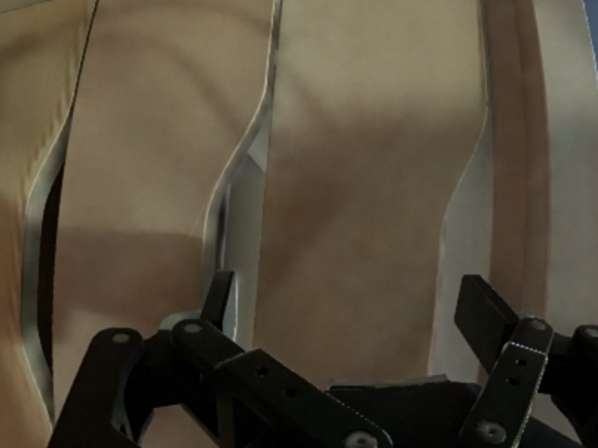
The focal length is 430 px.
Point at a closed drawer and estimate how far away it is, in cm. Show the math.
Location: (333, 246)
Endpoints: (265, 173), (455, 190)
Apparent size = √((455 − 265)² + (190 − 173)²) = 191 px
Real size ≈ 8.3 cm
Distance from the camera = focal length × real size ÷ apparent size = 430 × 8.3 ÷ 191 = 18.7 cm
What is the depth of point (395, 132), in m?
0.180
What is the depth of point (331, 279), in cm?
18.2
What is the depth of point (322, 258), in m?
0.183
